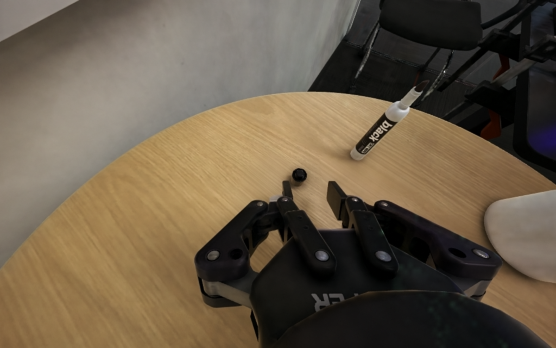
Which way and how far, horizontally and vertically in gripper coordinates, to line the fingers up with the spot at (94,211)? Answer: Left: 0.255 m, down: 0.041 m
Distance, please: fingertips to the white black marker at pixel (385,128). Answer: 0.101 m
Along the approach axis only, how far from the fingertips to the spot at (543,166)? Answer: 0.073 m
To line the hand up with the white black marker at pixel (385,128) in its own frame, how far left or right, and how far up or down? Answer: Right: 0.080 m, up: 0.058 m
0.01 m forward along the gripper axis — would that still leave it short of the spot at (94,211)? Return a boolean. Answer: True
